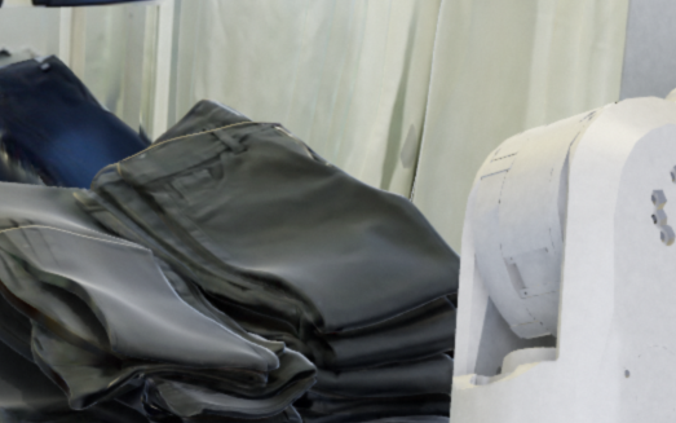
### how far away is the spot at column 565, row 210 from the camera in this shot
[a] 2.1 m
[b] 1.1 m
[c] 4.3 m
b

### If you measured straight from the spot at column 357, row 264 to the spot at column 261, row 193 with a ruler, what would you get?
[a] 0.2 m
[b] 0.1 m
a

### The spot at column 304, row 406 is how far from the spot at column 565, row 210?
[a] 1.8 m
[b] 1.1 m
b

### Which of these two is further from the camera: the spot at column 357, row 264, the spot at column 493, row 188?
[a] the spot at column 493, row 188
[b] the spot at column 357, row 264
b

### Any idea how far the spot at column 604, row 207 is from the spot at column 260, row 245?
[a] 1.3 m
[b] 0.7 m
a

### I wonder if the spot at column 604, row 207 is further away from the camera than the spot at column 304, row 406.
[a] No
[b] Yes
a

